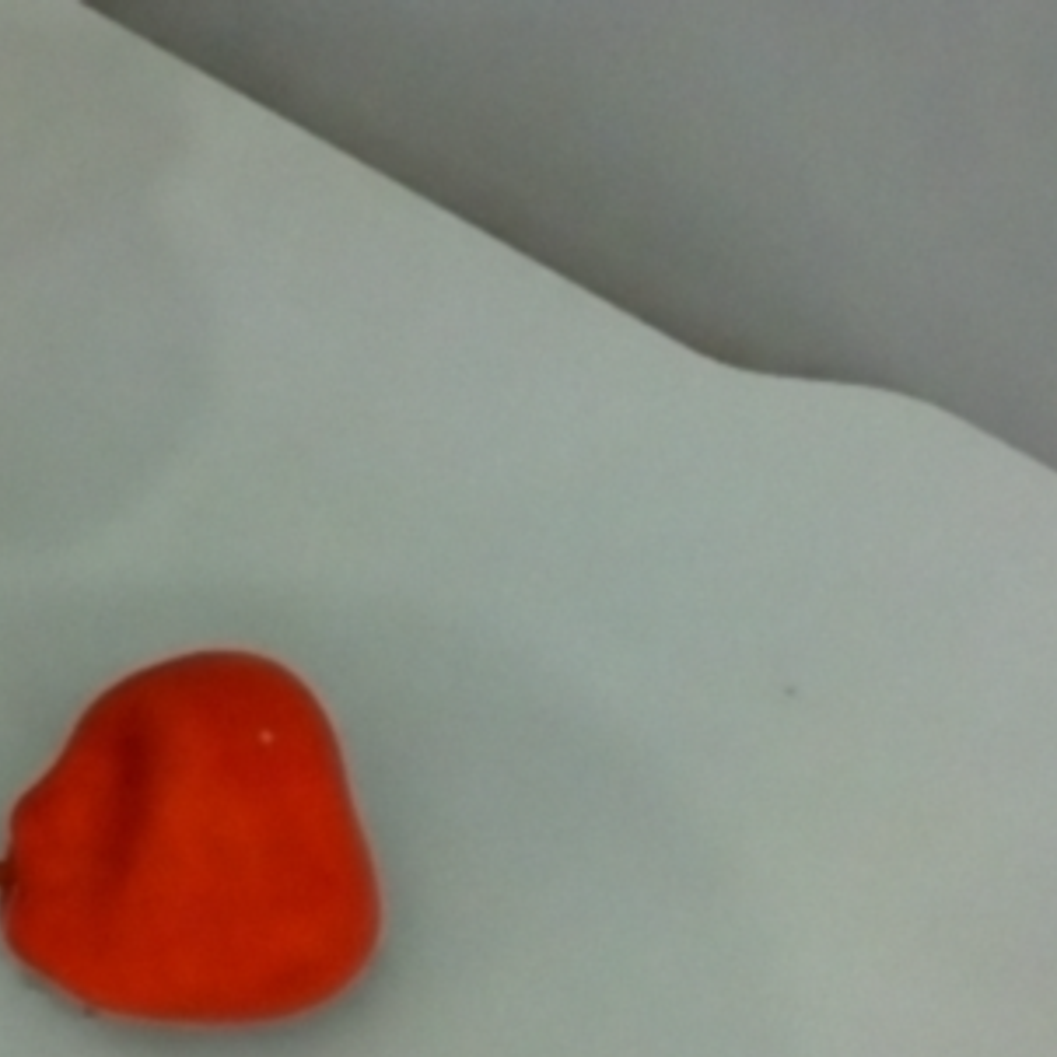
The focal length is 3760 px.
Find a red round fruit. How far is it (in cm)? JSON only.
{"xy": [166, 820], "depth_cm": 79.8}
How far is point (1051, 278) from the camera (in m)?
0.895
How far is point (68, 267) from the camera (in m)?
1.008
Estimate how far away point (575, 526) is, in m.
0.933
